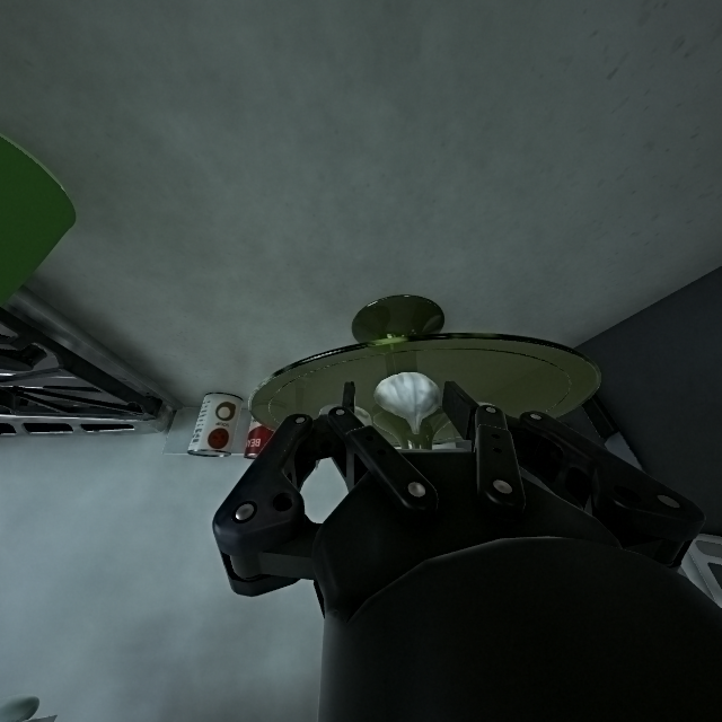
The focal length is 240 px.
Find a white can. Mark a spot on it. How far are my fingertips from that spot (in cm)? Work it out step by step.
Where the fingertips would meet: pixel (398, 392), depth: about 17.2 cm
White can: pixel (211, 440), depth: about 44.3 cm
Ahead = object depth - fingertip depth = 44.3 - 17.2 = 27.1 cm
Right of the fingertips: about -30.0 cm
Down from the fingertips: about 12.4 cm
Total distance = sqrt(ahead^2 + right^2 + down^2) = sqrt(27.1^2 + (-30.0)^2 + 12.4^2) = 42.3 cm
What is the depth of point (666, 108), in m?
0.136
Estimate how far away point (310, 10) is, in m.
0.106
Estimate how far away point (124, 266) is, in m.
0.221
